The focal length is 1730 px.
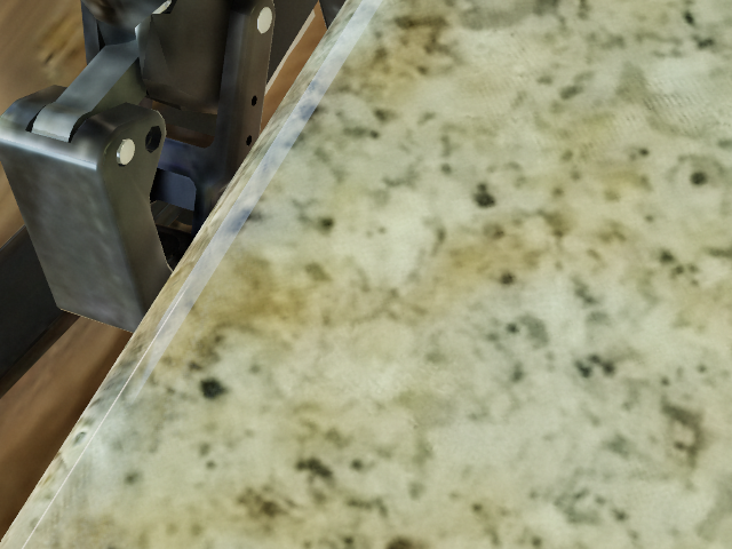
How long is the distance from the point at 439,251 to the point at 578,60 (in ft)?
0.180

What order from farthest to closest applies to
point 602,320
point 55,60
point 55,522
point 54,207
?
point 55,60 > point 54,207 > point 602,320 > point 55,522

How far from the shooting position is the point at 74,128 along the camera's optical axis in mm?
347

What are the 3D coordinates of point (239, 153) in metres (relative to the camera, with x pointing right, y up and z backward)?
(-0.028, 0.027, -0.383)

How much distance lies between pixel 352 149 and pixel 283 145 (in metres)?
0.014

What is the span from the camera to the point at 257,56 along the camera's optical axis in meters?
0.380

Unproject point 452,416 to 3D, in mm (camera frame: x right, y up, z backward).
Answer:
(16, -26, -317)

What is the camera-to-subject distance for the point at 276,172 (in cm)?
34.3

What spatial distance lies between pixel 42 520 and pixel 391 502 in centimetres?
6.2

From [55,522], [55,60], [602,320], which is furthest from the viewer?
[55,60]

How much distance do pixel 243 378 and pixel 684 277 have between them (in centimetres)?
8.7

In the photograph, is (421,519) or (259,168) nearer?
(421,519)

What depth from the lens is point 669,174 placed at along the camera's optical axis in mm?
344

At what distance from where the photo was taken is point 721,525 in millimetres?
308

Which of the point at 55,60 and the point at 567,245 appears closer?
the point at 567,245

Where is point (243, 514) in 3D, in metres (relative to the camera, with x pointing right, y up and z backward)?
(-0.022, -0.042, -0.306)

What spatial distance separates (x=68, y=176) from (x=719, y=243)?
130 millimetres

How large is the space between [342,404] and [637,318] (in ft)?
0.193

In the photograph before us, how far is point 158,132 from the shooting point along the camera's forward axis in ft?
1.176

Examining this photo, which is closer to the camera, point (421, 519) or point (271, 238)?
point (421, 519)

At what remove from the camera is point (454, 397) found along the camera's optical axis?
1.046 feet

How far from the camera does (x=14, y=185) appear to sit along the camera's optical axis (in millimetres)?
360

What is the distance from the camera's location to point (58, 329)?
1.263 meters
